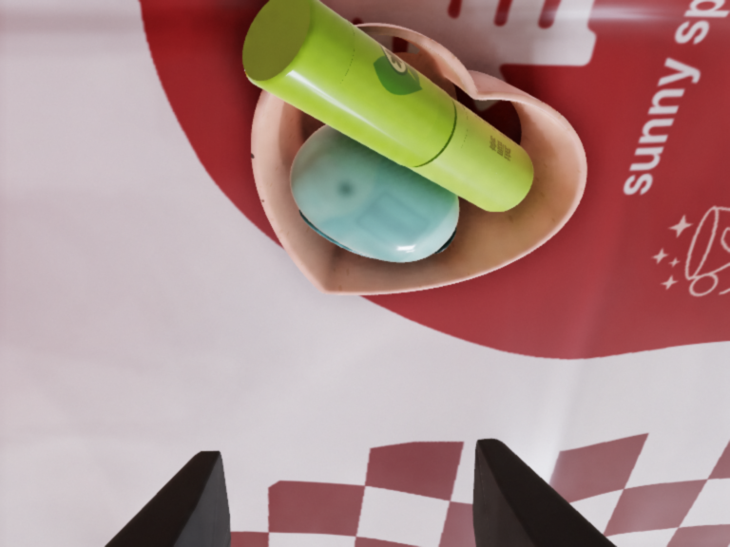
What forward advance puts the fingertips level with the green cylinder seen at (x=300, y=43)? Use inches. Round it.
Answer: 2
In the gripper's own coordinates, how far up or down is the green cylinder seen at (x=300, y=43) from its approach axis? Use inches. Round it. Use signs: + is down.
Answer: -2
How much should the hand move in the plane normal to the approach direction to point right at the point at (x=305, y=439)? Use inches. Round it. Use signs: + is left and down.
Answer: [1, 4]
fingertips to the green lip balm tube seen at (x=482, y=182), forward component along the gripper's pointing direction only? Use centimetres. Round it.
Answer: 8
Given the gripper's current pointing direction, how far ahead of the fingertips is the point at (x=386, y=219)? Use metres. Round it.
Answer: 0.08
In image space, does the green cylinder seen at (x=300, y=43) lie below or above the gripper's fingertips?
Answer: Above.
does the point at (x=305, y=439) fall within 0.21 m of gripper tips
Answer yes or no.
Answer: Yes.
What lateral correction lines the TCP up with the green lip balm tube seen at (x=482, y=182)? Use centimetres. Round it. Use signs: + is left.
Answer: -3
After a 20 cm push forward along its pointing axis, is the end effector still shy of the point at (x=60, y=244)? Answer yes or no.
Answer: No.
